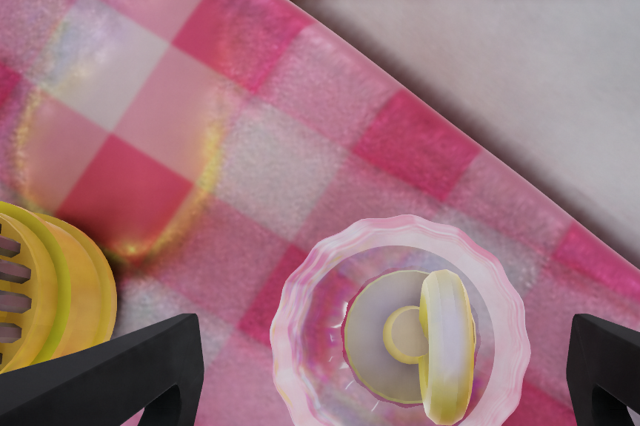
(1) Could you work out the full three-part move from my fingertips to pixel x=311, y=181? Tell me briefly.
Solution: Pixel x=311, y=181 is 0.020 meters left, 0.009 meters up and 0.067 meters forward.
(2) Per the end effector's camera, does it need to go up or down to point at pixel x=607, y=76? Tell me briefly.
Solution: Head up to aim at pixel x=607, y=76.
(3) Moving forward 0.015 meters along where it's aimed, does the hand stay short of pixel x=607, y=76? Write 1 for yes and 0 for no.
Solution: 1
